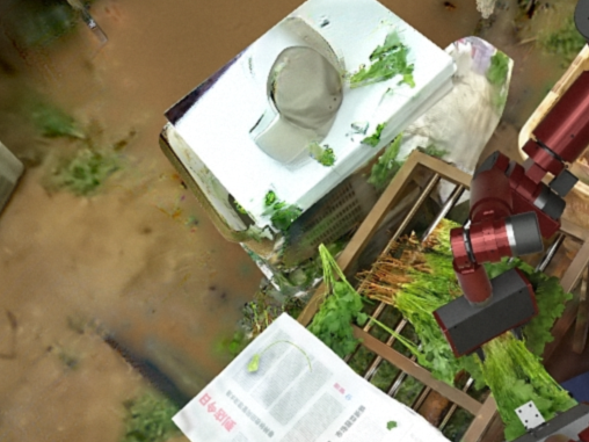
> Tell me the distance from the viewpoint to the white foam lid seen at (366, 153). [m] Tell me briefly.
The white foam lid seen at (366, 153) sits about 1.73 m away.
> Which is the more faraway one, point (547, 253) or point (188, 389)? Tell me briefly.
The more distant is point (188, 389).
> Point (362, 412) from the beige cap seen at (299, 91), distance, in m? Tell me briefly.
roughly 0.73 m
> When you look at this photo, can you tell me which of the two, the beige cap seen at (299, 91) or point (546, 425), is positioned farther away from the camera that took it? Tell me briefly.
That's the beige cap seen at (299, 91).
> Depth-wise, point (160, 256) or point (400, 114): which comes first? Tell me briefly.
point (400, 114)
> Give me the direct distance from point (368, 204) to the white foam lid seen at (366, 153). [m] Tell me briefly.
Around 0.38 m, point to point.
